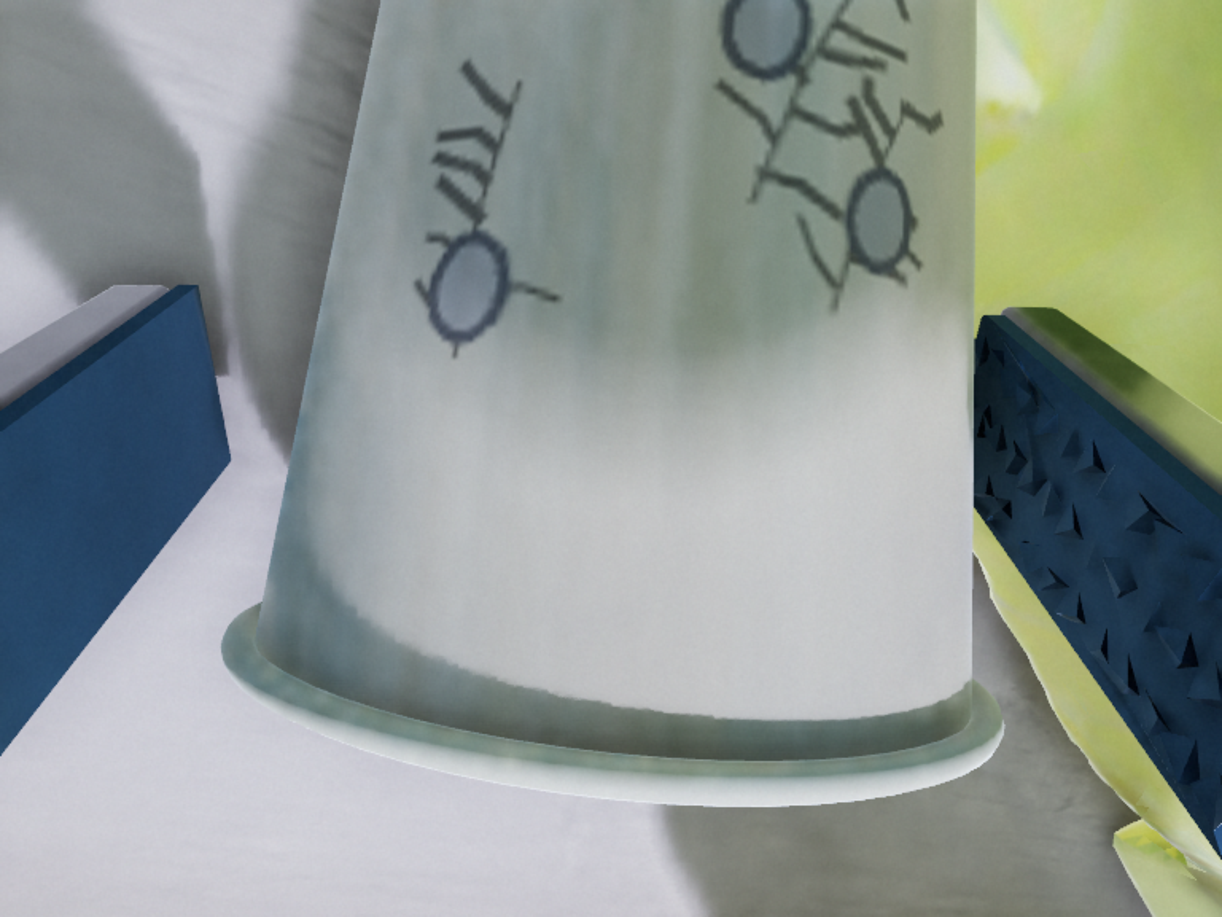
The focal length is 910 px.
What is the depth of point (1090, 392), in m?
0.075
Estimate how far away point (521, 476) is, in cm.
6.0
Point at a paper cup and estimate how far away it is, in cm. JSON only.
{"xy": [595, 300], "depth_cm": 6.1}
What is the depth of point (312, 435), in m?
0.073
